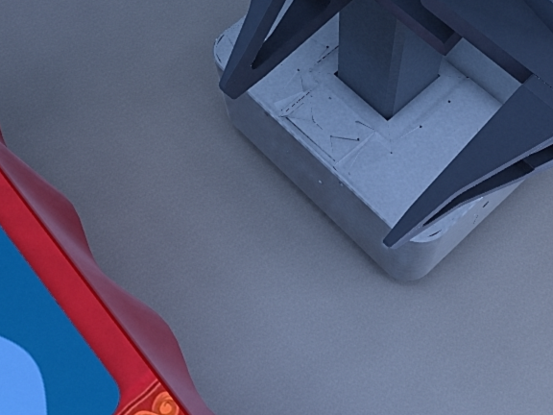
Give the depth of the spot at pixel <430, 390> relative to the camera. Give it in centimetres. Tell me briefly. Maybe 114.1 centimetres.
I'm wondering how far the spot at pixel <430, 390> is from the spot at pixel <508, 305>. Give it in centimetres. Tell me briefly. Around 20.2 centimetres, point to point.
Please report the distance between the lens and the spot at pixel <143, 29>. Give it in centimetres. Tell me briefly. Maybe 147.4 centimetres.
